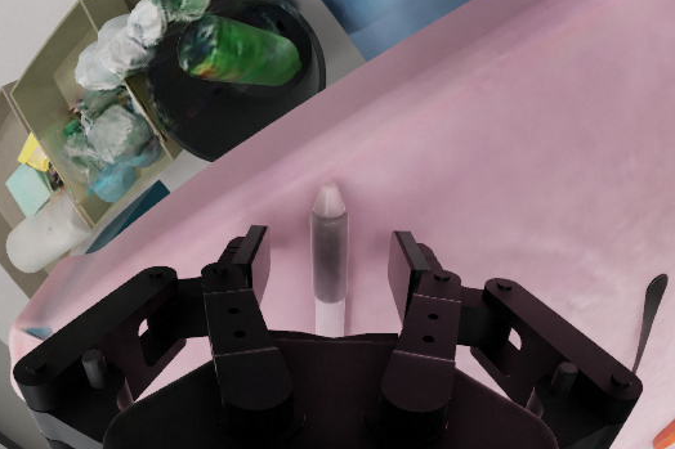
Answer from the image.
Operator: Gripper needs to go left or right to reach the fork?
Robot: right
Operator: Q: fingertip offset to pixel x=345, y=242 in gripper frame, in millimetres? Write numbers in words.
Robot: right six millimetres / up three millimetres / forward five millimetres
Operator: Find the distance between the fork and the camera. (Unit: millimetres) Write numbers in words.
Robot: one hundred ninety-nine millimetres
